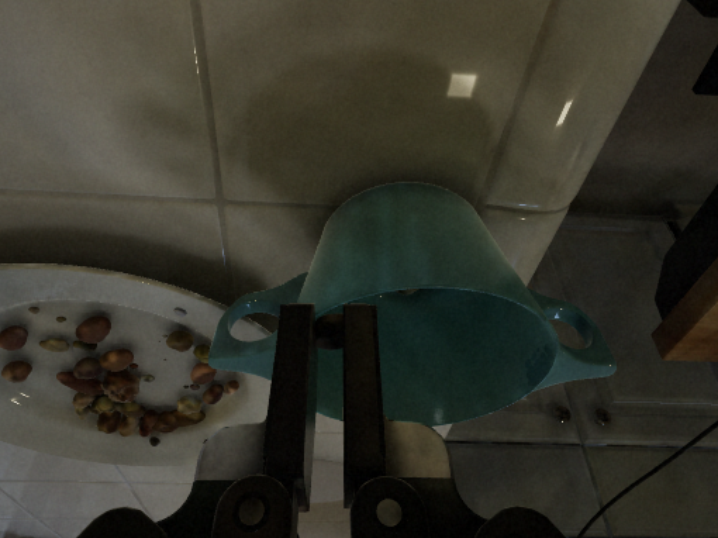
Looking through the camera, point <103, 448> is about 346 mm away.
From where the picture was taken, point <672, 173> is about 1431 mm away.
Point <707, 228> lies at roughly 503 mm from the camera.
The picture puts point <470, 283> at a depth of 153 mm.
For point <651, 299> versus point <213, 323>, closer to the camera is point <213, 323>.
